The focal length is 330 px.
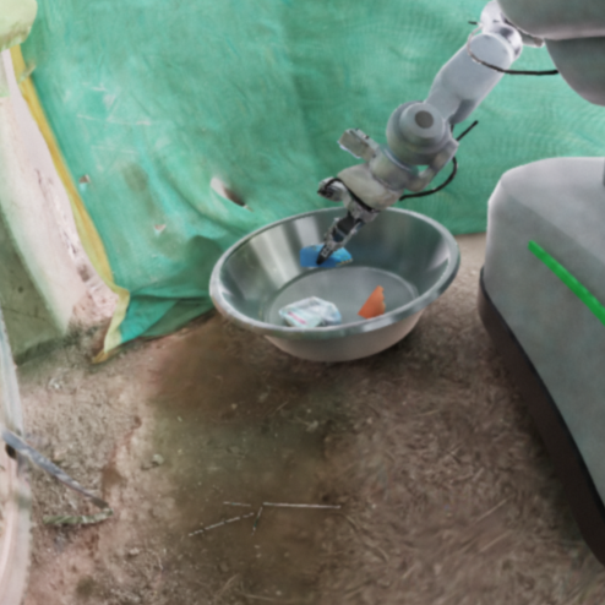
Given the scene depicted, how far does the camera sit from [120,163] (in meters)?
0.62

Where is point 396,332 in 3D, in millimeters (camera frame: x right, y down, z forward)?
(132, 44, 448)

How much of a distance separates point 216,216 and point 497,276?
0.59 m

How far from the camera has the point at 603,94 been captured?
0.15 meters

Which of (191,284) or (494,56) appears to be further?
(191,284)

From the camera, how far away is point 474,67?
33.0cm

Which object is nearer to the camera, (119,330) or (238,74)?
(238,74)

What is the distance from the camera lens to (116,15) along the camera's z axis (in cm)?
40.9

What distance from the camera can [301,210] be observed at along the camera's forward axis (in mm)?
732

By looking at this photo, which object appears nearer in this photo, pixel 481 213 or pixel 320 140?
pixel 320 140

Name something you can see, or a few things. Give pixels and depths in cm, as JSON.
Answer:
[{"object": "turquoise bicycle", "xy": [11, 461], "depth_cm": 27.1}]

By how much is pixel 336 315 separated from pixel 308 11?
63.2cm

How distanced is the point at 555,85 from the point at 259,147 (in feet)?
2.47

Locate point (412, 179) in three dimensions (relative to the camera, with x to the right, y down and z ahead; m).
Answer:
(0.162, -0.176, 0.432)

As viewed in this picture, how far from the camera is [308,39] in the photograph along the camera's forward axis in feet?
1.73

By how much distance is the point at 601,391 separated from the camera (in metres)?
0.17

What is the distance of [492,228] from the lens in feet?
1.16

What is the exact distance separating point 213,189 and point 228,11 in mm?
404
